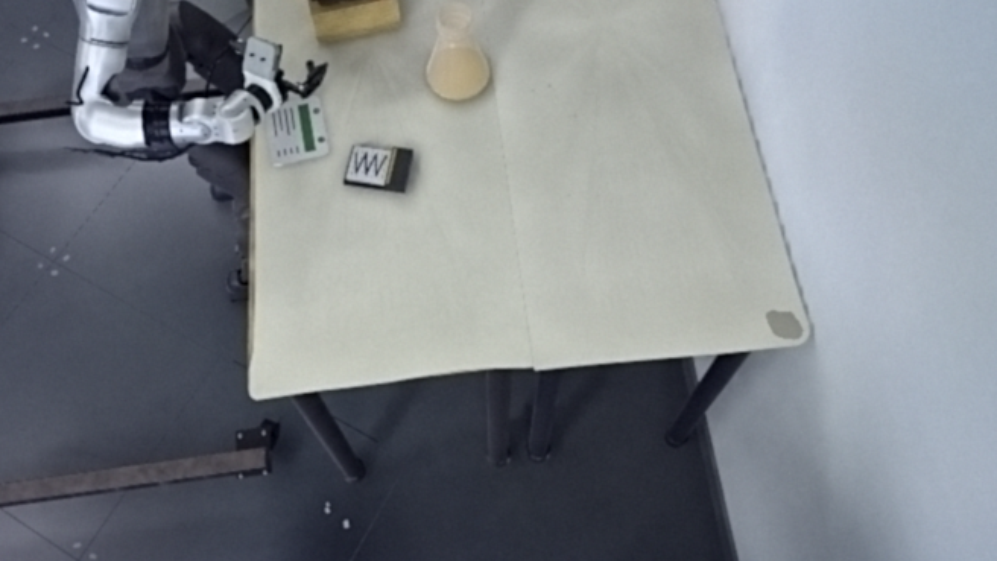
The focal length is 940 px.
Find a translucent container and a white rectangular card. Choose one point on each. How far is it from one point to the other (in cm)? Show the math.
Translucent container: at (453, 50), depth ≈ 145.7 cm
White rectangular card: at (300, 140), depth ≈ 150.9 cm
Offset across the image ≈ 28.2 cm
Depth offset = 150.9 - 145.7 = 5.2 cm
Straight-line distance = sqrt(offset across the image^2 + depth offset^2) = sqrt(28.2^2 + 5.2^2) = 28.7 cm
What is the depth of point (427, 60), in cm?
158.1
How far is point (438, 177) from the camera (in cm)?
147.3
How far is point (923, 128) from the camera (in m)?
0.978
